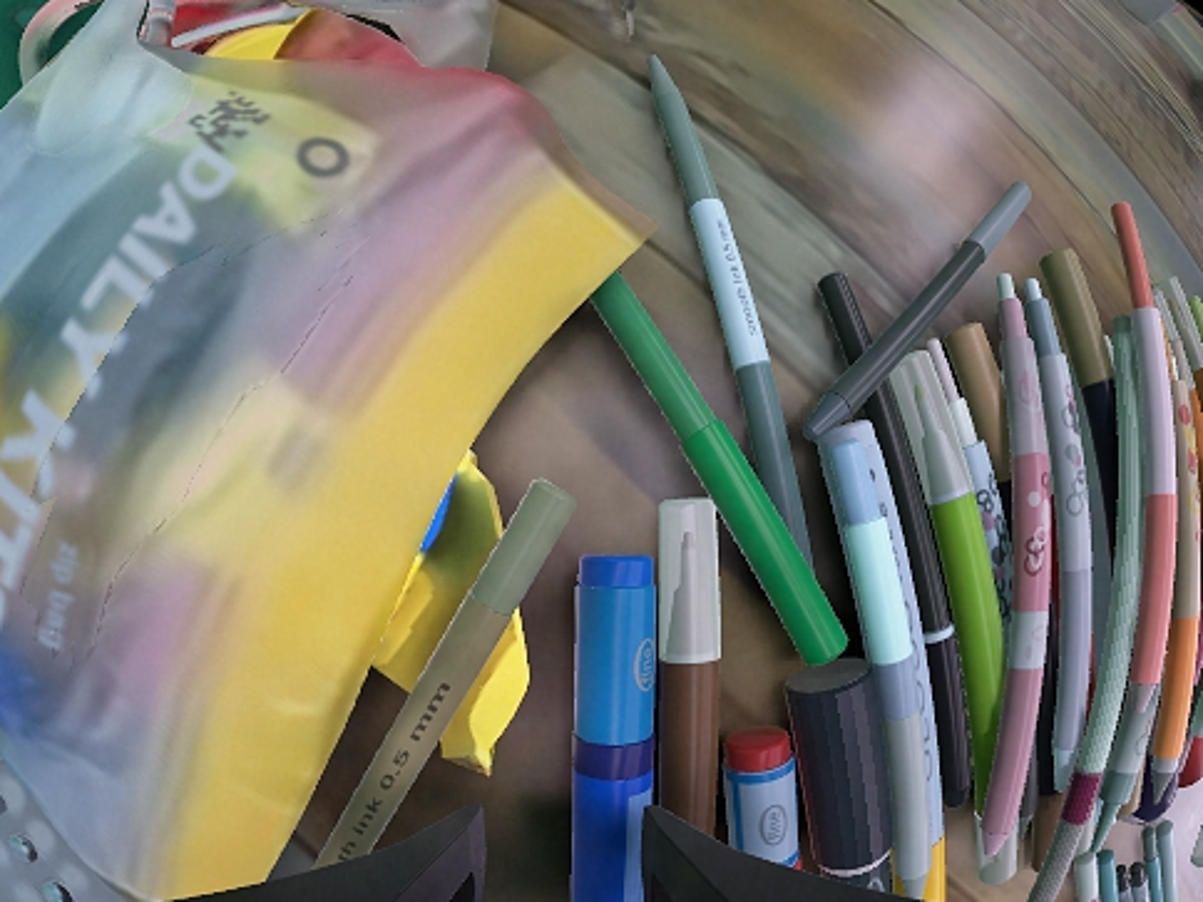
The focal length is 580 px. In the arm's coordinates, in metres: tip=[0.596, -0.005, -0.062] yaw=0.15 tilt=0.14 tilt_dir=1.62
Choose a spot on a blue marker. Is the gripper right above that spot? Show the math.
Blue marker: pixel (615, 744)
Spot straight below the gripper: (562, 793)
Error right in the picture ≈ 0.010 m
Error up in the picture ≈ 0.019 m
Picture right, in the arm's axes = (cos(yaw), sin(yaw)) = (cos(0.15), sin(0.15)) = (0.989, 0.149)
Picture up, in the arm's axes = (-sin(yaw), cos(yaw)) = (-0.149, 0.989)
Move = error right × picture right + error up × picture up = 0.010 × (0.989, 0.149) + 0.019 × (-0.149, 0.989) = (0.007, 0.020) m
Target = tip + move = (0.596, -0.005) + (0.007, 0.020) = (0.603, 0.015) m
Distance to move = √(0.007² + 0.020²) = 0.021 m
Lined up (within 0.02 m)? 0.021 ≥ 0.02, so no
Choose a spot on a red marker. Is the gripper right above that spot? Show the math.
Red marker: pixel (749, 771)
Spot straight below the gripper: (562, 793)
Error right in the picture ≈ 0.038 m
Error up in the picture ≈ 0.009 m
Picture right, in the arm's axes = (cos(yaw), sin(yaw)) = (cos(0.15), sin(0.15)) = (0.989, 0.149)
Picture up, in the arm's axes = (-sin(yaw), cos(yaw)) = (-0.149, 0.989)
Move = error right × picture right + error up × picture up = 0.038 × (0.989, 0.149) + 0.009 × (-0.149, 0.989) = (0.036, 0.015) m
Target = tip + move = (0.596, -0.005) + (0.036, 0.015) = (0.632, 0.010) m
Distance to move = √(0.036² + 0.015²) = 0.039 m
Lined up (within 0.02 m)? 0.039 ≥ 0.02, so no
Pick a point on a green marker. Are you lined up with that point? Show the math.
Green marker: pixel (736, 480)
Spot straight below the gripper: (562, 793)
Error right in the picture ≈ 0.034 m
Error up in the picture ≈ 0.070 m
Picture right, in the arm's axes = (cos(yaw), sin(yaw)) = (cos(0.15), sin(0.15)) = (0.989, 0.149)
Picture up, in the arm's axes = (-sin(yaw), cos(yaw)) = (-0.149, 0.989)
Move = error right × picture right + error up × picture up = 0.034 × (0.989, 0.149) + 0.070 × (-0.149, 0.989) = (0.023, 0.074) m
Target = tip + move = (0.596, -0.005) + (0.023, 0.074) = (0.619, 0.069) m
Distance to move = √(0.023² + 0.074²) = 0.077 m
Lined up (within 0.02 m)? 0.077 ≥ 0.02, so no
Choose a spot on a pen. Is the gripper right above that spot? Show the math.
Pen: pixel (667, 105)
Spot straight below the gripper: (562, 793)
Error right in the picture ≈ 0.028 m
Error up in the picture ≈ 0.170 m
Picture right, in the arm's axes = (cos(yaw), sin(yaw)) = (cos(0.15), sin(0.15)) = (0.989, 0.149)
Picture up, in the arm's axes = (-sin(yaw), cos(yaw)) = (-0.149, 0.989)
Move = error right × picture right + error up × picture up = 0.028 × (0.989, 0.149) + 0.170 × (-0.149, 0.989) = (0.002, 0.172) m
Target = tip + move = (0.596, -0.005) + (0.002, 0.172) = (0.598, 0.167) m
Distance to move = √(0.002² + 0.172²) = 0.172 m
Lined up (within 0.02 m)? 0.172 ≥ 0.02, so no
